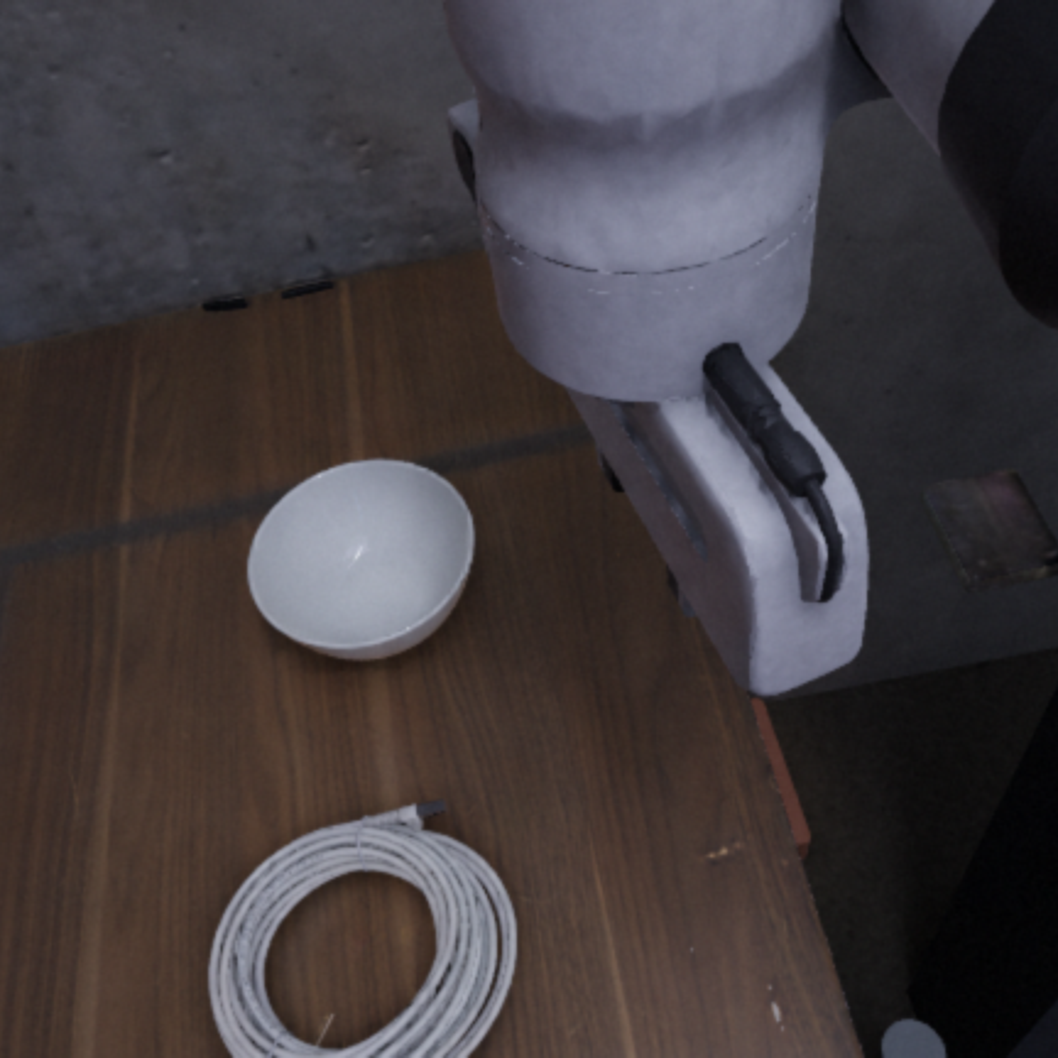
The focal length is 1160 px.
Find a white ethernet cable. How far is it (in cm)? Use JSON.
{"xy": [243, 917], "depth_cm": 62.2}
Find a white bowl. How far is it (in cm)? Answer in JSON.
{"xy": [348, 549], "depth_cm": 77.5}
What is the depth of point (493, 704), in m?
0.710
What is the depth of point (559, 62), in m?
0.232
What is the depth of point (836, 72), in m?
0.271
